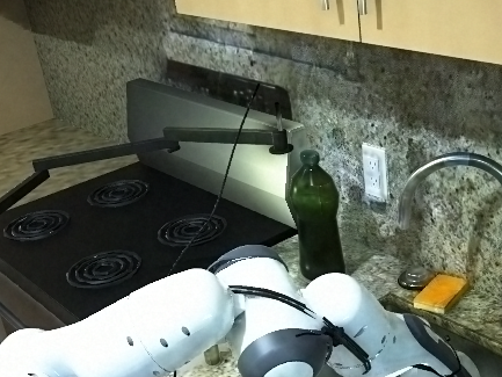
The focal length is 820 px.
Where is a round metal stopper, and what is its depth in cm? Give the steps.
Location: (415, 281)
Endpoints: (405, 288), (425, 268)
Size in the image = √((425 - 405)² + (288 - 268)²) = 28 px
Physical size ≈ 6.3 cm
Depth = focal length · physical size / size in the image = 820 · 6.3 / 28 = 184.5 cm
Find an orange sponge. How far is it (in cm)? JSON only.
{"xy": [443, 290], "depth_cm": 166.0}
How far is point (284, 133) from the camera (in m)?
1.410
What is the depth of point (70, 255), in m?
2.016
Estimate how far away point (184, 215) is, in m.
2.149
